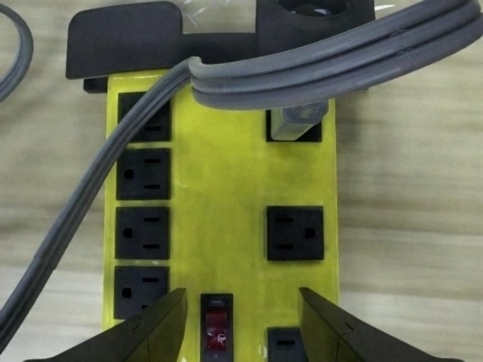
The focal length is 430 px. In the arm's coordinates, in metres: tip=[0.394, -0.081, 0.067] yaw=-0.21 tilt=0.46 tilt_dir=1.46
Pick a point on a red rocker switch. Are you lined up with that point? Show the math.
Red rocker switch: at (219, 321)
Where the gripper would land: (245, 285)
Offset right in the image ≈ -0.012 m
Offset up in the image ≈ -0.016 m
Image right, in the arm's axes = (cos(yaw), sin(yaw)) = (cos(-0.21), sin(-0.21)) = (0.978, -0.208)
Image up, in the arm's axes = (-sin(yaw), cos(yaw)) = (0.208, 0.978)
Move = offset right × image right + offset up × image up = -0.012 × (0.978, -0.208) + (-0.016) × (0.208, 0.978) = (-0.015, -0.013) m
Target = tip + move = (0.394, -0.081) + (-0.015, -0.013) = (0.379, -0.094) m
Distance to move = √((-0.015)² + (-0.013)²) = 0.01985 m
Lined up (within 0.02 m)? 0.01985 < 0.02, so yes
